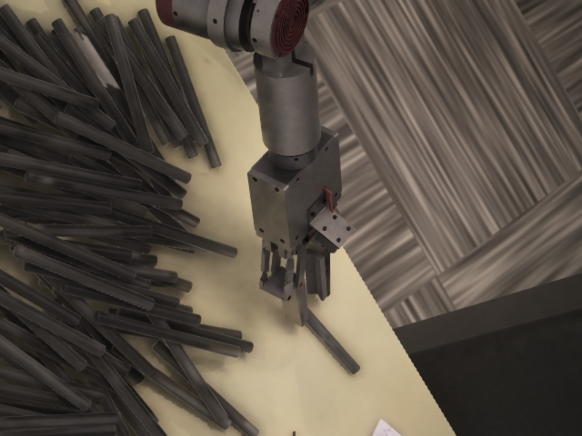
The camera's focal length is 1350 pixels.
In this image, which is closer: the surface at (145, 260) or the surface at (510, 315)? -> The surface at (145, 260), it seems.
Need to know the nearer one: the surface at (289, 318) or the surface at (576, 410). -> The surface at (289, 318), I think.
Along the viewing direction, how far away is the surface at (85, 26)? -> Close to 1.27 metres.
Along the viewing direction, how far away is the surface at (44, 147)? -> It's roughly 1.22 metres from the lens.
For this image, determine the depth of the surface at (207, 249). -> Somewhere near 1.26 metres.
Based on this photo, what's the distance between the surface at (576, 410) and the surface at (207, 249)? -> About 0.51 metres apart.
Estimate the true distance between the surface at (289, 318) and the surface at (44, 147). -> roughly 0.29 metres
